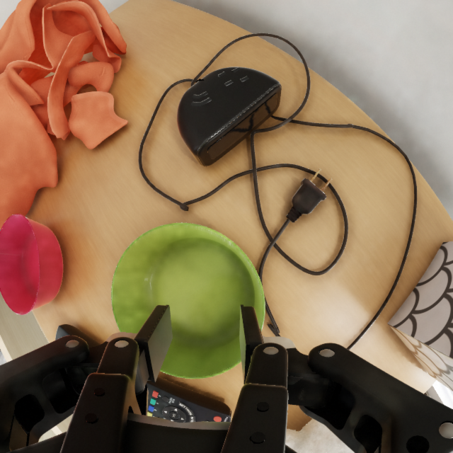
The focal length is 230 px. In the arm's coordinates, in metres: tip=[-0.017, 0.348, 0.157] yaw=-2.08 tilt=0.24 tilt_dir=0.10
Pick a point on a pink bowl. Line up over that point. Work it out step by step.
Pink bowl: pixel (27, 238)
Where the gripper would land: (227, 294)
Error right in the picture ≈ -0.278 m
Error up in the picture ≈ 0.049 m
Picture right, in the arm's axes = (cos(yaw), sin(yaw)) = (cos(-2.08), sin(-2.08)) = (-0.487, -0.873)
Picture up, in the arm's axes = (-sin(yaw), cos(yaw)) = (0.873, -0.487)
Move = error right * picture right + error up * picture up = -0.278 * (-0.487, -0.873) + 0.049 * (0.873, -0.487) = (0.178, 0.219) m
New position = tip + move = (-0.017, 0.348) + (0.178, 0.219) = (0.161, 0.567) m
Length of the move = sqrt(0.178^2 + 0.219^2) = 0.282 m
Lined up to begin with (within 0.02 m)? 0.282 >= 0.02, so no
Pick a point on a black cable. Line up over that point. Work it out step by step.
Black cable: pixel (312, 192)
Where the gripper would land: (227, 294)
Error right in the picture ≈ 0.074 m
Error up in the picture ≈ 0.086 m
Picture right, in the arm's axes = (cos(yaw), sin(yaw)) = (cos(-2.08), sin(-2.08)) = (-0.487, -0.873)
Picture up, in the arm's axes = (-sin(yaw), cos(yaw)) = (0.873, -0.487)
Move = error right * picture right + error up * picture up = 0.074 * (-0.487, -0.873) + 0.086 * (0.873, -0.487) = (0.039, -0.106) m
New position = tip + move = (-0.017, 0.348) + (0.039, -0.106) = (0.022, 0.242) m
Length of the move = sqrt(0.039^2 + (-0.106)^2) = 0.113 m
Lined up to begin with (within 0.02 m)? 0.113 >= 0.02, so no
